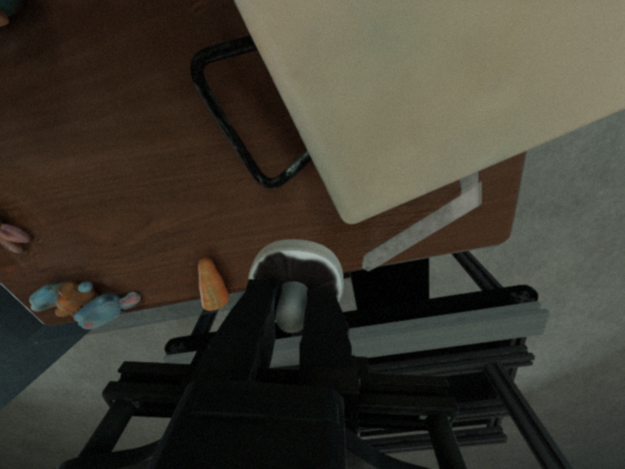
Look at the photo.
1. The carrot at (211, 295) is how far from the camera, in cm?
28.5 cm
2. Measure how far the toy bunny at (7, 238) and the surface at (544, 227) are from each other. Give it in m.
1.439 m
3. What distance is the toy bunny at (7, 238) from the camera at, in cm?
26.5 cm
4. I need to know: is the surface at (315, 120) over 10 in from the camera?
no
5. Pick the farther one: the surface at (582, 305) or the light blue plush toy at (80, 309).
the surface at (582, 305)
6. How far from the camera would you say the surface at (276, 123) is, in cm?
22.3 cm
